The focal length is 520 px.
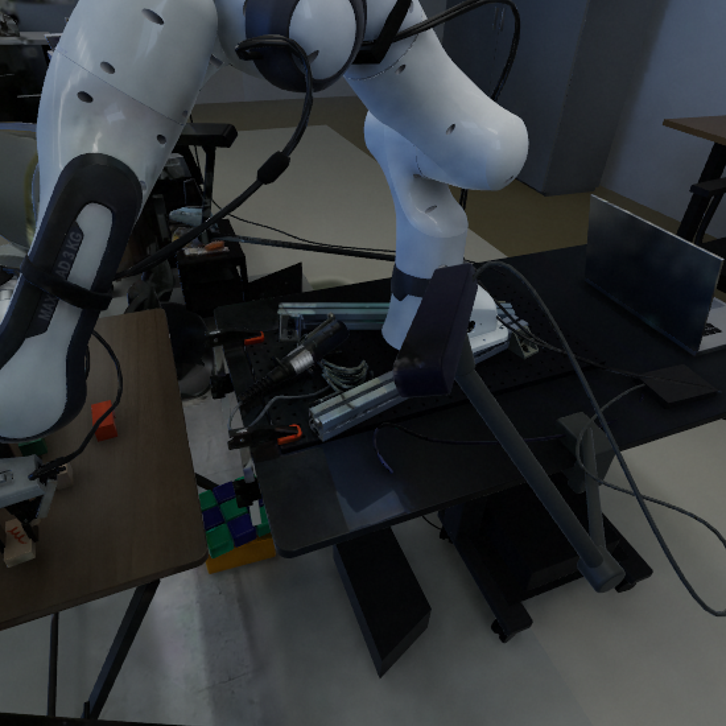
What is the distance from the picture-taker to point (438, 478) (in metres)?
0.746

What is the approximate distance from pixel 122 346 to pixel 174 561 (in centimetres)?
50.4

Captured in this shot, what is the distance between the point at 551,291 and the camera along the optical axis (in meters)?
1.171

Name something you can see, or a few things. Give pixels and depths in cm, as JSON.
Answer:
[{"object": "laptop", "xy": [664, 275], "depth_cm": 96.4}, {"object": "wooden brick", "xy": [21, 552], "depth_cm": 62.0}]

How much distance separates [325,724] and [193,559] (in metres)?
0.714

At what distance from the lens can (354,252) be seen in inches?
46.52

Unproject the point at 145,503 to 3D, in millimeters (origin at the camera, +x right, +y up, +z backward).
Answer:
(-303, -196, -726)

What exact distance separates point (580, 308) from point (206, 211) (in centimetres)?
84.4

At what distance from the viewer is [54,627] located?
1205 mm

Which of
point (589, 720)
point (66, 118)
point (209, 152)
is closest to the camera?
point (66, 118)

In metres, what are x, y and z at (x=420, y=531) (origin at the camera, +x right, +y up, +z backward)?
(0.166, -0.484, -1.508)

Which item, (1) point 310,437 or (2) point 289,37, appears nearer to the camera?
(2) point 289,37

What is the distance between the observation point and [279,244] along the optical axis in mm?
1172

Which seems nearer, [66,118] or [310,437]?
[66,118]

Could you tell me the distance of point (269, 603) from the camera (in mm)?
1331

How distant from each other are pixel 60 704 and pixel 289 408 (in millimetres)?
916

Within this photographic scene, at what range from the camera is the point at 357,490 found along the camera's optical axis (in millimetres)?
727

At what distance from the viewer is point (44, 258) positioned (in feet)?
1.281
